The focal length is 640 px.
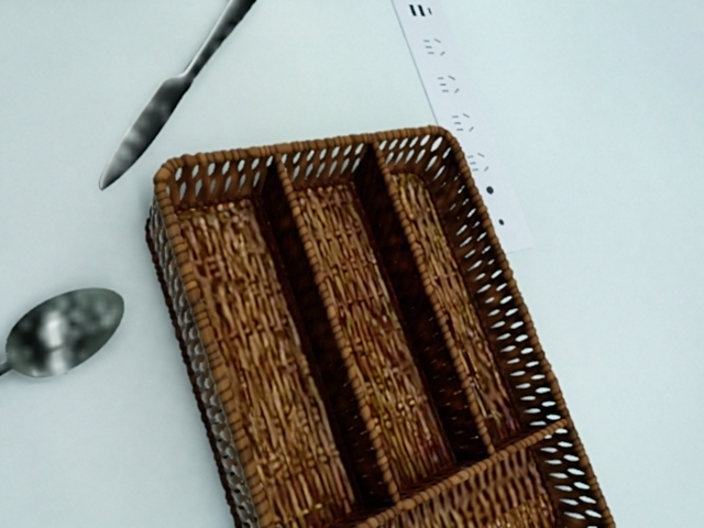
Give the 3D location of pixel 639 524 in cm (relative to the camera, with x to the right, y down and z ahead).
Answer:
(23.5, 21.3, 52.3)

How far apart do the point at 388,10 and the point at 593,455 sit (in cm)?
42.4

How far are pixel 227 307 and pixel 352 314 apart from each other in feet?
0.300

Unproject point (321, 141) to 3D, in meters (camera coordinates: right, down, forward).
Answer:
(-0.021, -0.084, 0.436)

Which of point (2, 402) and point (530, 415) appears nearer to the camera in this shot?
point (2, 402)

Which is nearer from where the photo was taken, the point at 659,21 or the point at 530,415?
the point at 530,415

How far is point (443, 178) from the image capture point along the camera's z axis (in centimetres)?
51.4

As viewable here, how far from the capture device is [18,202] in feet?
1.243

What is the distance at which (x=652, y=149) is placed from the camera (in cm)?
70.4

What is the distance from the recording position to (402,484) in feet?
1.414

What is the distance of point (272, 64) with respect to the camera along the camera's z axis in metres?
0.499

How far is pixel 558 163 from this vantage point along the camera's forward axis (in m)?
0.621

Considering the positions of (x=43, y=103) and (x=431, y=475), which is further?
(x=431, y=475)

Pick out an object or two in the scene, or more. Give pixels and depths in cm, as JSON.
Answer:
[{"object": "brown wicker cutlery tray", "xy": [307, 430], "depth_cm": 41.2}, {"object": "silver spoon", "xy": [74, 320], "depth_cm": 36.7}, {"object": "silver table knife", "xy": [166, 92], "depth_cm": 44.4}]

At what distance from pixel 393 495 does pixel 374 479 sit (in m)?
0.020

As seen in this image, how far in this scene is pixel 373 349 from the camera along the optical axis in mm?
454

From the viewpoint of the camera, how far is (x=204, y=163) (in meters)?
0.391

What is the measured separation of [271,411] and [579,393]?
0.908ft
